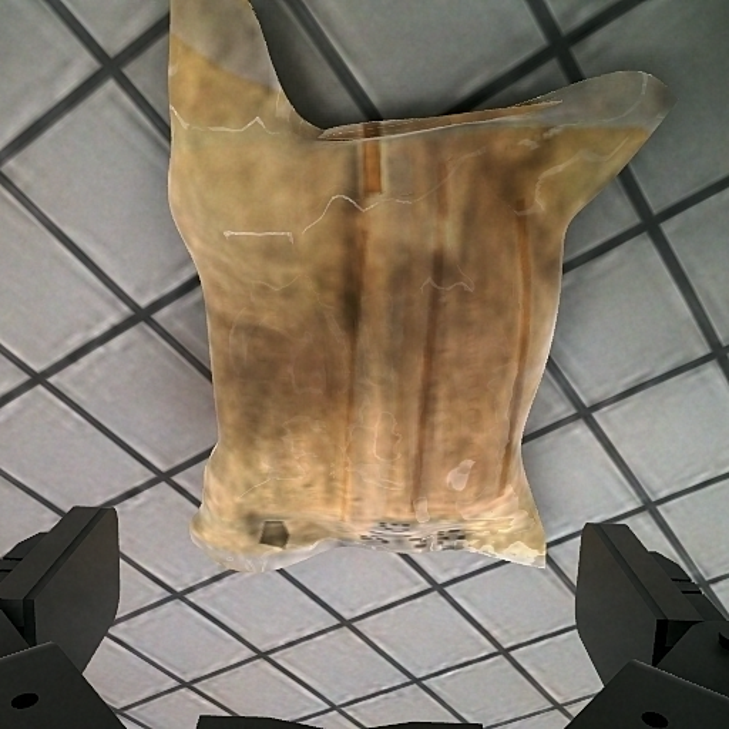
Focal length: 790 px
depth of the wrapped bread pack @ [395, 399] About 171 millimetres.
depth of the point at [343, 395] About 171 millimetres.
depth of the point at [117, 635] About 293 millimetres.
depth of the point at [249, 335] About 166 millimetres.
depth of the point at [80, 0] About 153 millimetres.
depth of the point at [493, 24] About 155 millimetres.
